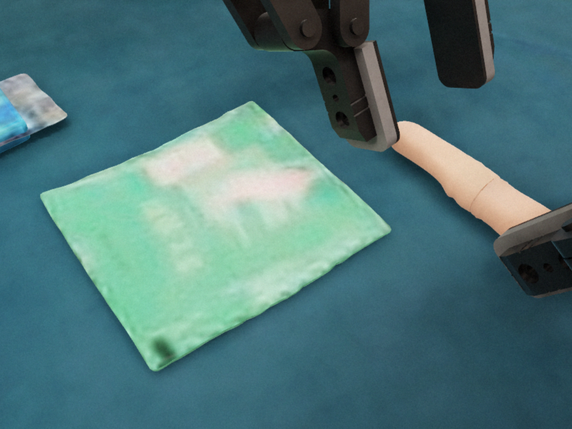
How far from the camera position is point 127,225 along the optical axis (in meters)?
0.219

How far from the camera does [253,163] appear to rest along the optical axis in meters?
0.240

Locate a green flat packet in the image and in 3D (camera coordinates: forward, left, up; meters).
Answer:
(247,194), at (0.229, 0.014, 0.008)

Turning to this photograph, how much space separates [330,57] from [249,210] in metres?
0.063

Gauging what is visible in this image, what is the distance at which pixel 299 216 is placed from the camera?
22.4cm

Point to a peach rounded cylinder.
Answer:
[446,159]

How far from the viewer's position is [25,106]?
0.256 m

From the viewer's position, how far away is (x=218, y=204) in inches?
8.81

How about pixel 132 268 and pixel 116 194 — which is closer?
pixel 132 268

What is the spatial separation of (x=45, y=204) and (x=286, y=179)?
90 millimetres

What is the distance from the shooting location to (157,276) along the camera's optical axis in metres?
0.206

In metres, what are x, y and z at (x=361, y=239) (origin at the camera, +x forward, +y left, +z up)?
(0.220, -0.027, -0.009)

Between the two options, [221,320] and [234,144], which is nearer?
[221,320]

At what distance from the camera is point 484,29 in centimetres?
22.5

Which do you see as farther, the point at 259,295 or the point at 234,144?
the point at 234,144

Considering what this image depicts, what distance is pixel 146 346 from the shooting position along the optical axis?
19.1cm

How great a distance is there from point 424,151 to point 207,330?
10.8 cm

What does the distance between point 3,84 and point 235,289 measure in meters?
0.146

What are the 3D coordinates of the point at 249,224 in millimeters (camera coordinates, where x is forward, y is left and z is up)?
(220, 13, -4)
